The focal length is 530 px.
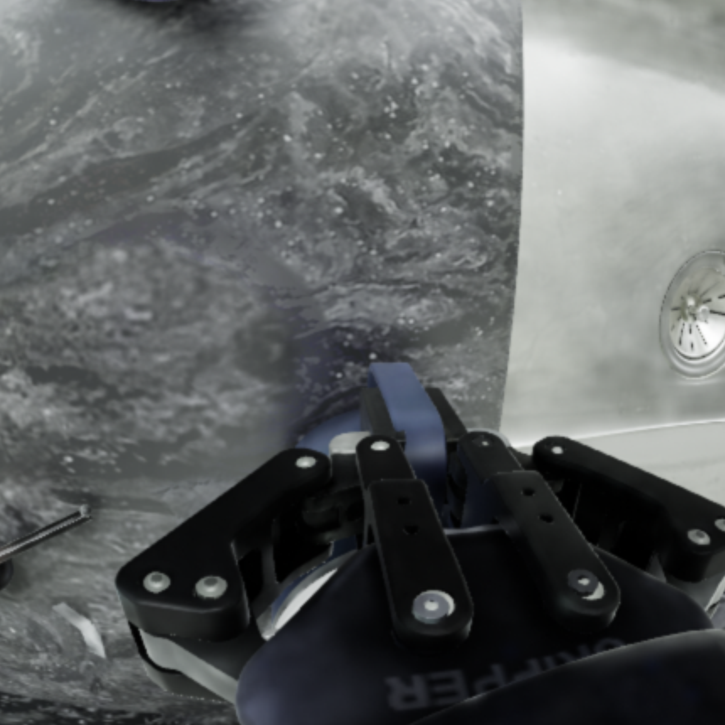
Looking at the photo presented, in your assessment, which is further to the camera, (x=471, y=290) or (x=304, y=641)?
(x=471, y=290)

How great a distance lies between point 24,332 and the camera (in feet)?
0.647

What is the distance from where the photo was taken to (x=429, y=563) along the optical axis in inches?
3.20

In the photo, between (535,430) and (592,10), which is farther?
(535,430)

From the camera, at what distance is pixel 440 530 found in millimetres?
89

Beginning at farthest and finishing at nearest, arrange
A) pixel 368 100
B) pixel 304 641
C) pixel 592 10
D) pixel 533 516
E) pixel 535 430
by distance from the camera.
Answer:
pixel 535 430 > pixel 592 10 > pixel 368 100 > pixel 533 516 > pixel 304 641

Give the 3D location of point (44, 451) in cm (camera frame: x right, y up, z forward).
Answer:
(-15.0, -4.1, 21.7)

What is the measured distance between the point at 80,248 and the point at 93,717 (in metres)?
0.319

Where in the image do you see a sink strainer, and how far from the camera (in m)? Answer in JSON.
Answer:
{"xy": [715, 312], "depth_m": 0.422}

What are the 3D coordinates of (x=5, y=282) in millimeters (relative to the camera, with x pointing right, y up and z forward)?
(-151, 36, 189)

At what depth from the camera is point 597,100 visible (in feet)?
1.084

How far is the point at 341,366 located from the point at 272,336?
0.032 m

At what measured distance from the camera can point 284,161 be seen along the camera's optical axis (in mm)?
190

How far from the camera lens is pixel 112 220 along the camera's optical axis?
18.8 centimetres

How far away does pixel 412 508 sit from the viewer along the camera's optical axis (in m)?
0.096

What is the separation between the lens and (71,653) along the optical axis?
266mm

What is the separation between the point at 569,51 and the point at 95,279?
340mm

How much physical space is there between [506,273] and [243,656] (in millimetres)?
183
